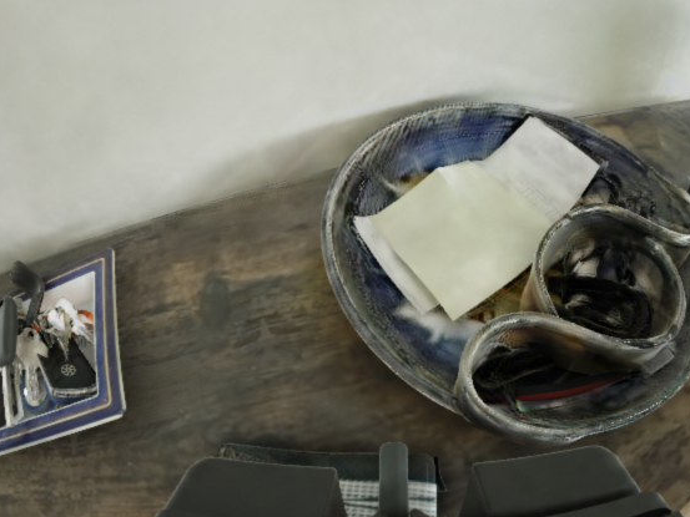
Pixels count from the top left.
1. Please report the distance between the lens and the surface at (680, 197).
approximately 9.1 in
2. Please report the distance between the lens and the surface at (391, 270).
approximately 9.9 in
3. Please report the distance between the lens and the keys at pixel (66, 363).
approximately 8.8 in
